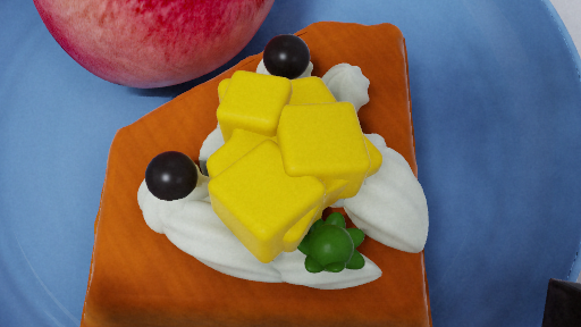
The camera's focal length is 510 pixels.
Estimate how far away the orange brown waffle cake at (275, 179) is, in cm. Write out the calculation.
Physical size: about 7.3 cm
Opposite edges: (105, 174), (419, 184)
Size in pixels = sqrt((419 - 105)^2 + (184 - 174)^2) = 314 px
Distance from the camera = focal length * physical size / size in pixels = 510 * 7.3 / 314 = 11.9 cm
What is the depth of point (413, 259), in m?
0.114
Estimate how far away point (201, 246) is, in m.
0.109
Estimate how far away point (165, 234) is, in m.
0.117
